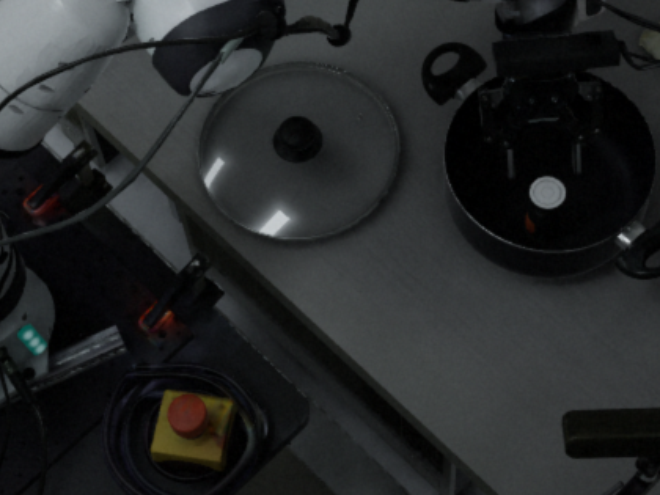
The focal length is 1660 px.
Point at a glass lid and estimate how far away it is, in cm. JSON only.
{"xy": [297, 162], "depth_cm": 198.4}
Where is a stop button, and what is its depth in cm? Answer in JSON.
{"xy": [184, 420], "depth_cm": 171.6}
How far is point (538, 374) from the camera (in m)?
1.875
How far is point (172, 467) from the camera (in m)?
1.785
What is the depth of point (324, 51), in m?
2.099
